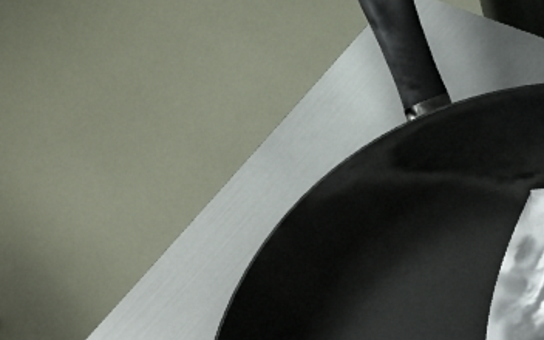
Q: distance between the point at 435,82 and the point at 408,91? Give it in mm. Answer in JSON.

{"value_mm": 15}

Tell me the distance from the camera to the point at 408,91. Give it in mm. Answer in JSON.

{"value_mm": 395}

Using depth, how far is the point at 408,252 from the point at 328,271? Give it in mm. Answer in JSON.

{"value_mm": 46}

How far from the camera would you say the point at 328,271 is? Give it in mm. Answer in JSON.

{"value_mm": 393}

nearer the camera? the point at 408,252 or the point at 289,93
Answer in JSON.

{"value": "point at 408,252"}

